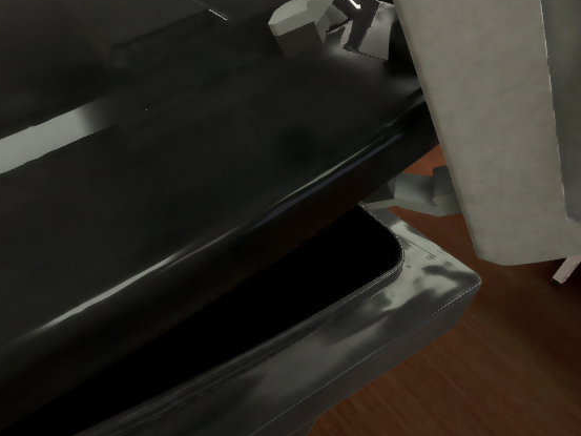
In this picture, how far from the camera is point (x=52, y=417)? I need it in inches. Just the number. 31.3
Point (x=399, y=225) or point (x=173, y=87): which one is nearer the camera? point (x=173, y=87)
nearer the camera? point (x=498, y=390) or point (x=38, y=275) point (x=38, y=275)
Not the pixel distance, the real one: how far is point (x=399, y=225) from point (x=52, y=417)? I need it in inches. Just the number. 29.8
what depth is point (x=171, y=307) at
I need it in inches. Just the number. 5.9
camera to point (x=100, y=40) distance pls
I need it in inches. Just the number. 7.7
What's the spatial distance between point (x=38, y=275) and point (x=171, y=307)? I need it in inches. Just the number. 1.7
